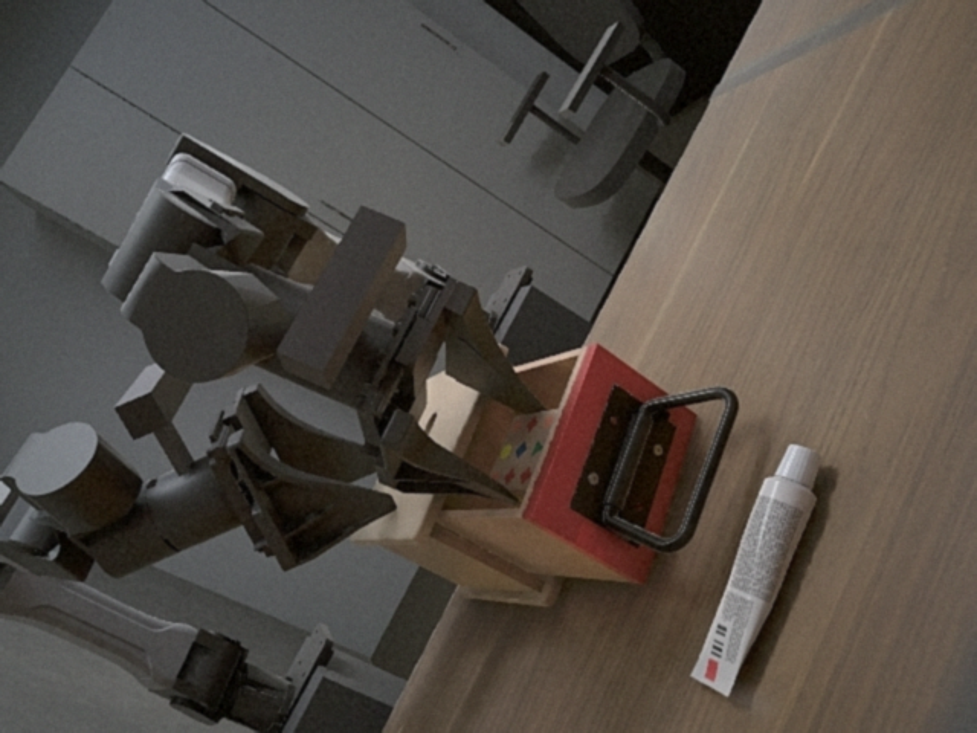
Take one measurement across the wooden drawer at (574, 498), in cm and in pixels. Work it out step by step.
Actual size ~ 14.9 cm
Edge pixels: (548, 573), (624, 361)
Apparent size = sqrt((624 - 548)**2 + (573 - 361)**2) = 225 px
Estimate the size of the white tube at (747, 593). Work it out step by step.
Actual size ~ 10.4 cm
Edge pixels: (709, 685), (794, 481)
Apparent size = sqrt((794 - 709)**2 + (685 - 481)**2) = 221 px
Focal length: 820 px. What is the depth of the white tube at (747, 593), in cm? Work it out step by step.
Distance = focal length * actual size / apparent size = 820 * 10.4 / 221 = 38.6 cm
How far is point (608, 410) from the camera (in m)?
0.48
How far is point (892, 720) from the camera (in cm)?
30.7
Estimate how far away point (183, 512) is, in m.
0.57
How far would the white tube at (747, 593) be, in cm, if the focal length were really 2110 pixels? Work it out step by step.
Distance = focal length * actual size / apparent size = 2110 * 10.4 / 221 = 99.3 cm
